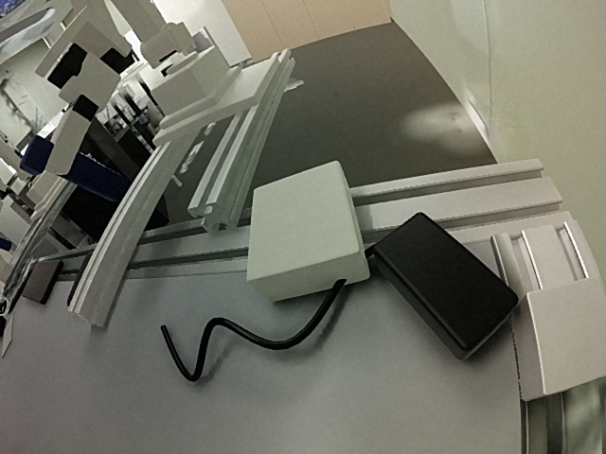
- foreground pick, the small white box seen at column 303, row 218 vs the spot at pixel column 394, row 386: The spot at pixel column 394, row 386
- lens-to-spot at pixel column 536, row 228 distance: 118 mm
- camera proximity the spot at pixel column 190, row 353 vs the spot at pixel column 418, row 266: The spot at pixel column 418, row 266
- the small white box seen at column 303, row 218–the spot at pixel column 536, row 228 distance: 130 mm
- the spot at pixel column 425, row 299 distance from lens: 108 mm
